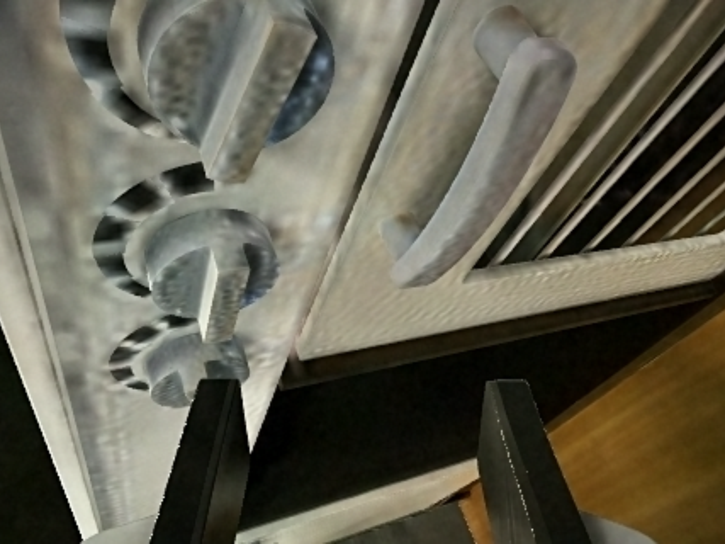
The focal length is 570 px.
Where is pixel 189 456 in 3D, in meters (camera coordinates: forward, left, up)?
(0.083, 0.025, -0.027)

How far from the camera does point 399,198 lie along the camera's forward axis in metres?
0.20

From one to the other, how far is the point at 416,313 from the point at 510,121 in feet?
0.52

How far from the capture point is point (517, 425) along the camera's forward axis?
89 millimetres

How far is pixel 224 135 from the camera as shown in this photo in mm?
114

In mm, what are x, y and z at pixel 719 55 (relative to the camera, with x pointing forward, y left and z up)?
(208, -128, 78)

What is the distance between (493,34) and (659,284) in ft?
1.00

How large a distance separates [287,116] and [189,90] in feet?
0.08

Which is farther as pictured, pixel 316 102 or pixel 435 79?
pixel 435 79

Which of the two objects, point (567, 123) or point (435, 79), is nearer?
point (435, 79)

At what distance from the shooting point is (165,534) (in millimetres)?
72

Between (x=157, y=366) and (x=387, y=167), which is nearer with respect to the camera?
(x=387, y=167)

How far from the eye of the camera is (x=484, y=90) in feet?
0.55

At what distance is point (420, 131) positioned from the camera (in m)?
0.17

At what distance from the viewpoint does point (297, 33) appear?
0.10 metres

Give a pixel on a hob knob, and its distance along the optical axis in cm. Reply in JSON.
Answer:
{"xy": [248, 58], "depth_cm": 10.6}

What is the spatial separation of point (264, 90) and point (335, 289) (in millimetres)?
136

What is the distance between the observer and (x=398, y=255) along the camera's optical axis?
0.658ft
